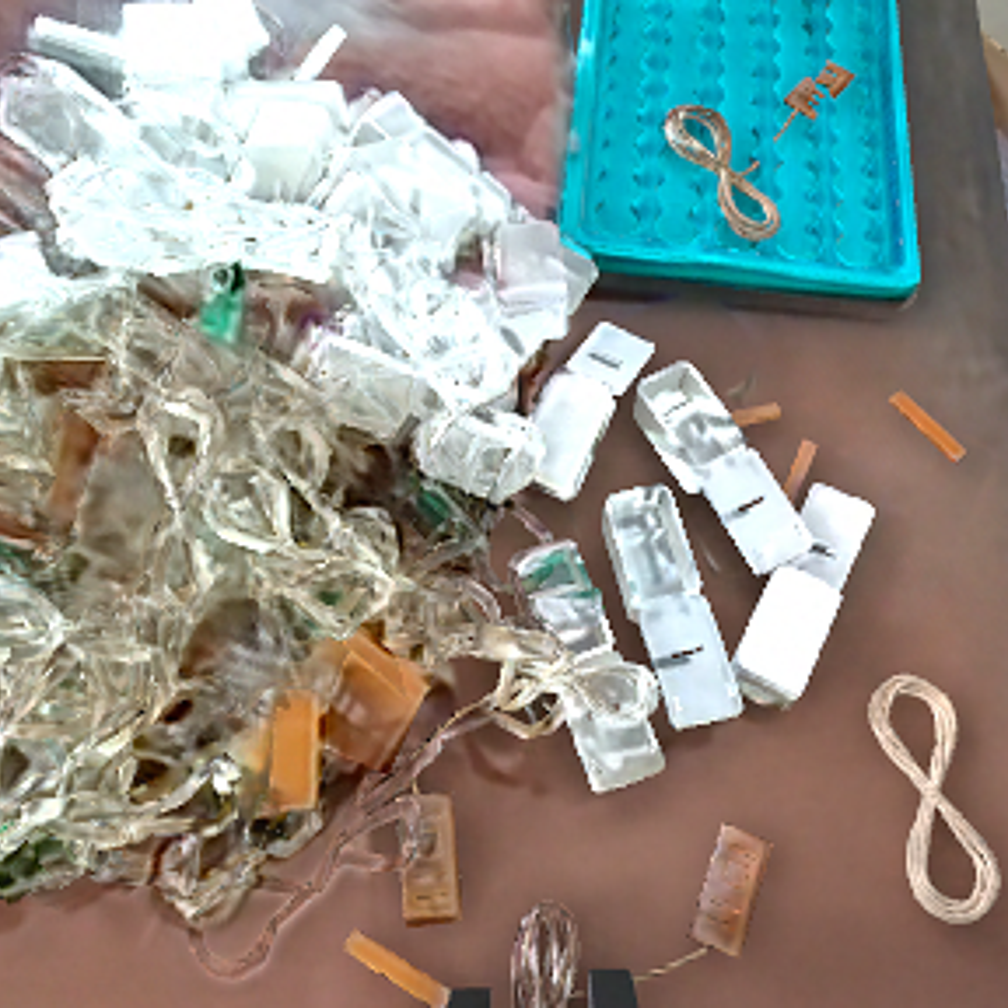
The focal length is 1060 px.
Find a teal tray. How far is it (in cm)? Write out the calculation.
Pixel: (838, 225)
Edge pixels: (567, 154), (909, 154)
Span in pixels = 909 - 567 = 342 px
Physical span ≈ 9.2 cm
Depth = focal length * physical span / span in pixels = 1060 * 9.2 / 342 = 28.5 cm
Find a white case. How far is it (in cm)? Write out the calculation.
Pixel: (586, 393)
Edge pixels: (543, 387), (608, 423)
Span in pixels = sqrt((608 - 543)^2 + (423 - 387)^2) = 74 px
Physical span ≈ 1.7 cm
Depth = focal length * physical span / span in pixels = 1060 * 1.7 / 74 = 24.4 cm
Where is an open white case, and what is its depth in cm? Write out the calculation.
Pixel: (771, 540)
Edge pixels: (652, 375), (786, 562)
Span in pixels = sqrt((786 - 652)^2 + (562 - 375)^2) = 230 px
Physical span ≈ 5.4 cm
Depth = focal length * physical span / span in pixels = 1060 * 5.4 / 230 = 24.9 cm
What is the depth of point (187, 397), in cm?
19.5
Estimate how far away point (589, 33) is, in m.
0.300
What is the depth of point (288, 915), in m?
0.206
